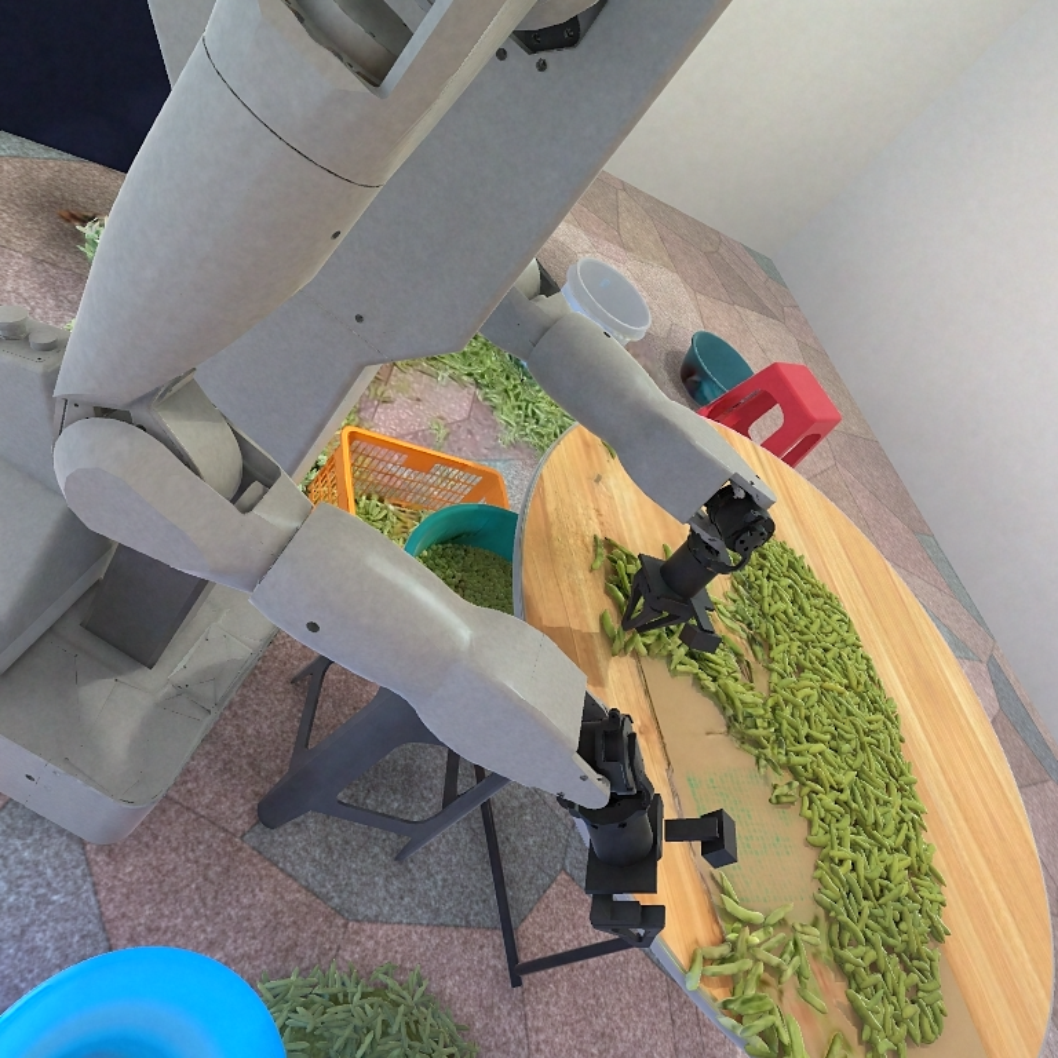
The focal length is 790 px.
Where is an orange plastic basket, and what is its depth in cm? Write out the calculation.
Location: (495, 495)
Opposite edges: (318, 471), (485, 465)
Size in the image = √((485 − 318)² + (471 − 465)²) = 167 px
Actual size ≈ 40.4 cm
Depth = focal length × actual size ÷ size in the image = 790 × 40.4 ÷ 167 = 191.1 cm
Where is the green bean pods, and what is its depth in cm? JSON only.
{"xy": [766, 1022], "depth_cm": 84.9}
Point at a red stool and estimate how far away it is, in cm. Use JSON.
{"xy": [813, 420], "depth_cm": 277.5}
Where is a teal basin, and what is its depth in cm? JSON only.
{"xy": [463, 521], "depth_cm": 121.5}
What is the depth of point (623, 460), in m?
0.938
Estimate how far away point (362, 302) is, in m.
0.668
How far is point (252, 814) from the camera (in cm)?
140.3
